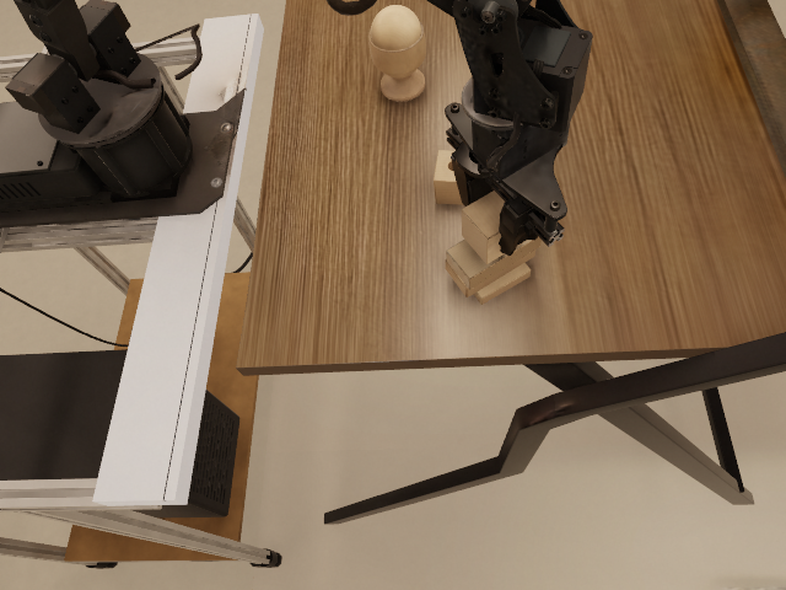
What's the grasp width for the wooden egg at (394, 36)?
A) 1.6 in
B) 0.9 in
A)
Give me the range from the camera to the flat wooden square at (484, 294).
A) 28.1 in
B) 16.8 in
B)
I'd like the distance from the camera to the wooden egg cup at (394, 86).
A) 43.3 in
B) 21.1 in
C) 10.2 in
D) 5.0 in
B)
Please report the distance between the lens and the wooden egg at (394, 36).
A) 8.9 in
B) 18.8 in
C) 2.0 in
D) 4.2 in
B)
